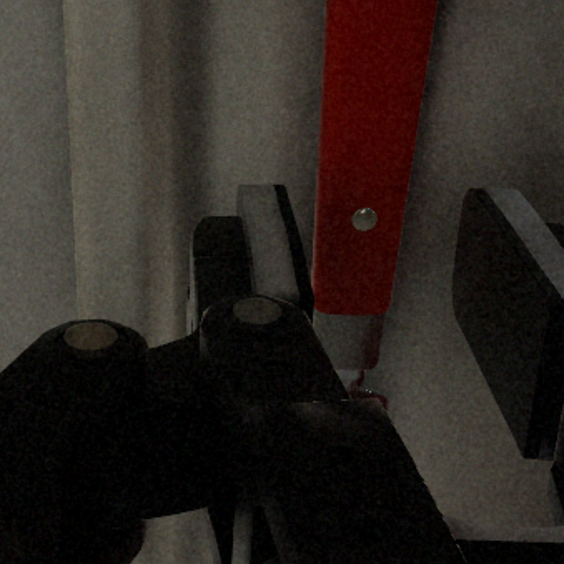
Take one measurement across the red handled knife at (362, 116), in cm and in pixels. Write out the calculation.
True span ≈ 1.7 cm
Endpoints: (319, 111), (418, 123)
Apparent span = √((418 − 319)² + (123 − 111)²) = 100 px
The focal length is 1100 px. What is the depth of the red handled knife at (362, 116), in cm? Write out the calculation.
Distance from the camera = focal length × true span ÷ apparent span = 1100 × 1.7 ÷ 100 = 18.7 cm
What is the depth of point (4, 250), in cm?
21.7
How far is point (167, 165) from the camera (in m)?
0.193
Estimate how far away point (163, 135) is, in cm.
18.9
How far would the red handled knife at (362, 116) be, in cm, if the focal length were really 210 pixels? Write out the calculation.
Distance from the camera = focal length × true span ÷ apparent span = 210 × 1.7 ÷ 100 = 3.6 cm
